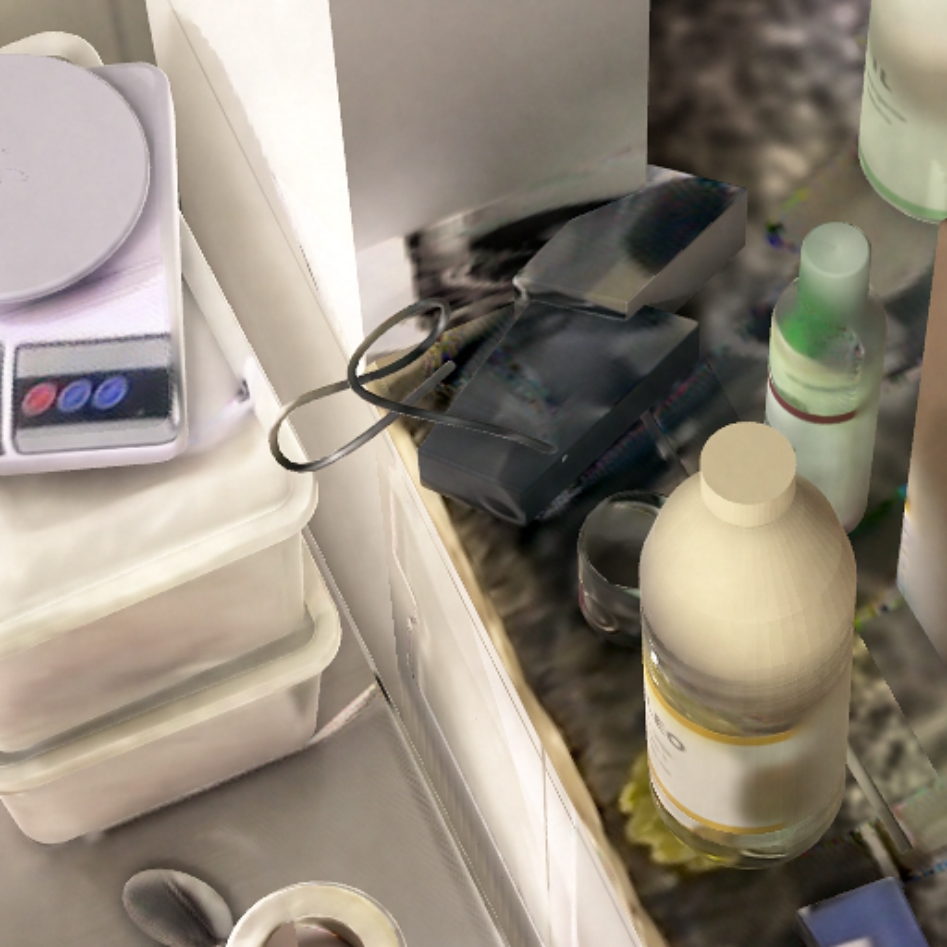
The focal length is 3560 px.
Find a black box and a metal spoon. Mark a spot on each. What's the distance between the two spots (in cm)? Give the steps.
Black box: at (552, 356), depth ≈ 156.5 cm
Metal spoon: at (167, 899), depth ≈ 173.8 cm
Difference in the image plane ≈ 31.8 cm
Depth difference = 173.8 − 156.5 = 17.3 cm
Total distance = √(difference in the image plane² + depth difference²) = √(31.8² + 17.3²) = 36.2 cm
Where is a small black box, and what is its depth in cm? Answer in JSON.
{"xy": [644, 235], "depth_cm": 157.7}
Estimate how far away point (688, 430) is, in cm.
158.1
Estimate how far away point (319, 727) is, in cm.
178.7
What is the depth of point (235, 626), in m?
1.647
